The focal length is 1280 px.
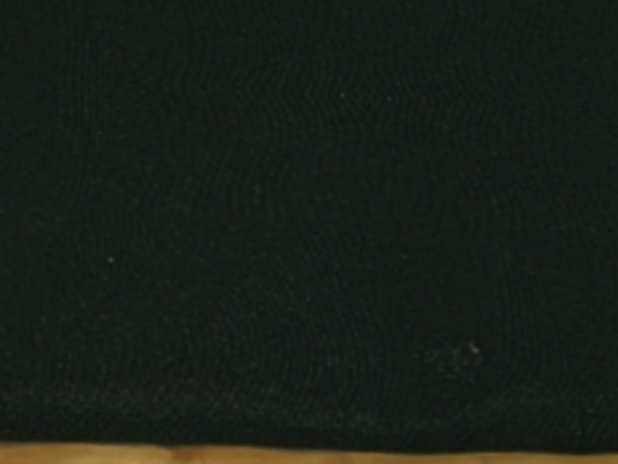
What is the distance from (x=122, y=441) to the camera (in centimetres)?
29.0

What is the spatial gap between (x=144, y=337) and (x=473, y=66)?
0.129m

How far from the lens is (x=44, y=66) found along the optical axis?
1.096ft

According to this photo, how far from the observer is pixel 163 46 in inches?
13.63

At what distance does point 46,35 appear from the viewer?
1.112 ft

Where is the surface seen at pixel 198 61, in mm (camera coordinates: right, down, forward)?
(-30, -46, 347)

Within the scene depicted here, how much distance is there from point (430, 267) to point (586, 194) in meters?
0.053

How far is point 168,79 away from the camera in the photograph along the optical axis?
13.44 inches

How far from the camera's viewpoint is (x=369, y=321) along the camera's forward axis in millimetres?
320

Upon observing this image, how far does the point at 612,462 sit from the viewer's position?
0.322 metres

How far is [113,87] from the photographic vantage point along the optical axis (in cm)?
33.6

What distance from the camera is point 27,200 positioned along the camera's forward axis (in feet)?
1.029

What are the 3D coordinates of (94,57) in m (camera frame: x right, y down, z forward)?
(-0.057, -0.047, 0.339)

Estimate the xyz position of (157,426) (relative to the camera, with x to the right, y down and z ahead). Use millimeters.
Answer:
(-35, 45, 291)
